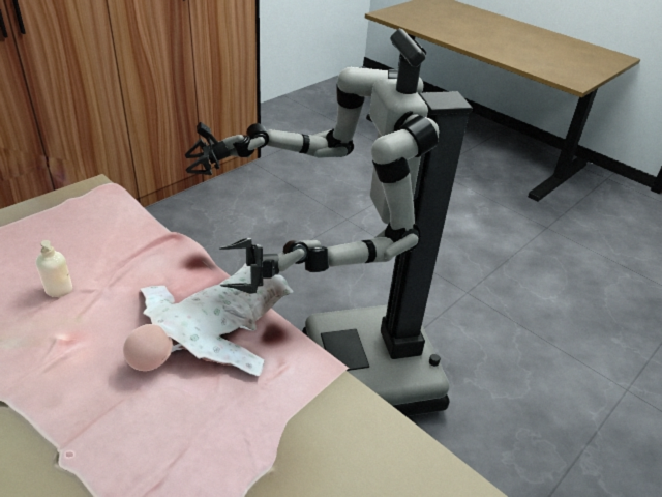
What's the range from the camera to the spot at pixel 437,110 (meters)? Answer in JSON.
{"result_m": 1.70}
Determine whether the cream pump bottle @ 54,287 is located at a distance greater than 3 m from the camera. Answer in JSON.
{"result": false}
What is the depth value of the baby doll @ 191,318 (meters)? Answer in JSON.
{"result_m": 1.56}
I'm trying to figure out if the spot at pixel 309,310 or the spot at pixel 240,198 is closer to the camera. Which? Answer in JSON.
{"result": "spot at pixel 309,310"}
